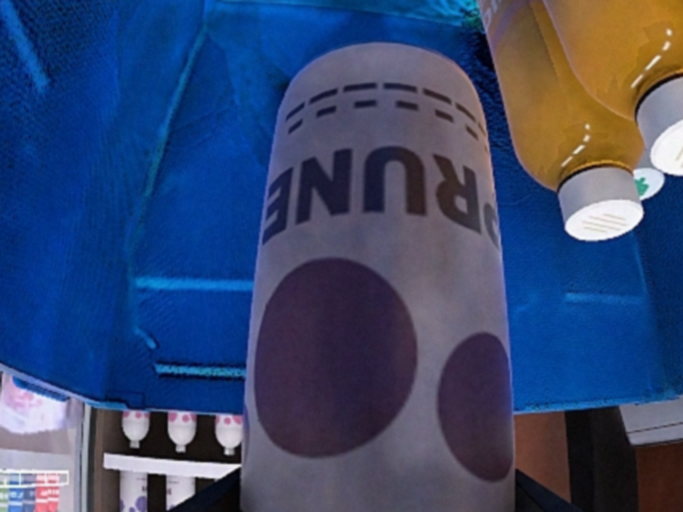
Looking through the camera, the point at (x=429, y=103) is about 10.9cm away.
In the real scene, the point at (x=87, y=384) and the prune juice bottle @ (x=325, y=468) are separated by 18.3cm, point to point.
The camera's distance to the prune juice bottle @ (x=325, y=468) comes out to 7.7cm.
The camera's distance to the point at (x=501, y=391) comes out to 9.0cm.
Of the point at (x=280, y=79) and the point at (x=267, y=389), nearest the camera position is the point at (x=267, y=389).
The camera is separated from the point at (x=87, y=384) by 20.8cm.
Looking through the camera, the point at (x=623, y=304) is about 28.6cm away.
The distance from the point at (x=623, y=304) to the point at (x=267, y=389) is 28.7cm.
